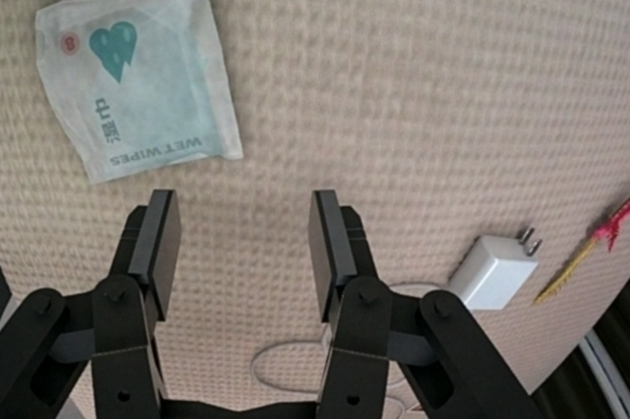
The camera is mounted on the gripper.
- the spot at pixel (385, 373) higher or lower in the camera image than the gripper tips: lower
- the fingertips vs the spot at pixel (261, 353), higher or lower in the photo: higher
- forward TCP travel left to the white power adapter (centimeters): 6
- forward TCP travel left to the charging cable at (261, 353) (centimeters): 8
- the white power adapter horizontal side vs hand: right
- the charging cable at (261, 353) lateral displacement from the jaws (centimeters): right by 1
